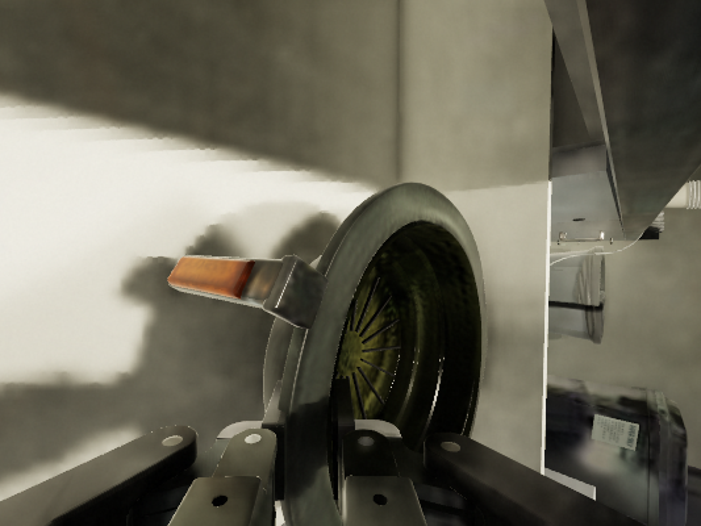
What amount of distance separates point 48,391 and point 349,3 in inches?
11.56

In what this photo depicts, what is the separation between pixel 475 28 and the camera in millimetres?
256

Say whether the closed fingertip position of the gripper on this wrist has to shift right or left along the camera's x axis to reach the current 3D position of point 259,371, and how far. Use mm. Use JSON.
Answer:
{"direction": "left", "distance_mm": 39}

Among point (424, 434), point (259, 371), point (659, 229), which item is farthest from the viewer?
point (659, 229)

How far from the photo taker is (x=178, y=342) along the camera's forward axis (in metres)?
0.148

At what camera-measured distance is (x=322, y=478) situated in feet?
0.345

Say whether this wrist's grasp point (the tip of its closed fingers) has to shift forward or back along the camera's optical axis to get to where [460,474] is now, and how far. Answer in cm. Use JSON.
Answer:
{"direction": "back", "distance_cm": 5.7}

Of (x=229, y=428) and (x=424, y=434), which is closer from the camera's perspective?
(x=229, y=428)

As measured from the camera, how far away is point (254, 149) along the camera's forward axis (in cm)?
17.8

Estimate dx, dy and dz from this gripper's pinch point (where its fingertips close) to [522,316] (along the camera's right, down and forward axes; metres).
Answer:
(0.137, -0.017, 0.118)

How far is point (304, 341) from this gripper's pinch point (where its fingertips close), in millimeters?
42

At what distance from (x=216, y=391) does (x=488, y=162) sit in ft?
0.795

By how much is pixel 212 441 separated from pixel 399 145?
0.882 feet

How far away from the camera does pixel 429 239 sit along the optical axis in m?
0.196

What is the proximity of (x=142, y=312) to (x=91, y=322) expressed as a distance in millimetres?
19

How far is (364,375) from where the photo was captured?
0.213m

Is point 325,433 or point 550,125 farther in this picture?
point 550,125

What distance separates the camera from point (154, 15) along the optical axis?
136 mm

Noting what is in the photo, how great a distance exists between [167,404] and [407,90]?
0.978 feet

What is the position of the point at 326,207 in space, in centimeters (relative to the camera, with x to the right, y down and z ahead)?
(-1.8, -3.9, 22.6)

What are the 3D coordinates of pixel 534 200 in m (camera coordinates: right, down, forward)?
(0.127, -0.044, 0.236)

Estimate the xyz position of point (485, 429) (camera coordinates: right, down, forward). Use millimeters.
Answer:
(104, 130, 261)

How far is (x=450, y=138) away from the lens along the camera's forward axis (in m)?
0.271

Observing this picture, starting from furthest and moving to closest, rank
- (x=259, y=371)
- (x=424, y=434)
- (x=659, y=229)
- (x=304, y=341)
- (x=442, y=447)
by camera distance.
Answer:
1. (x=659, y=229)
2. (x=424, y=434)
3. (x=259, y=371)
4. (x=304, y=341)
5. (x=442, y=447)

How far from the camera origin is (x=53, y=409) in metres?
0.112

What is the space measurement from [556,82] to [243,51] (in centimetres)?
22.3
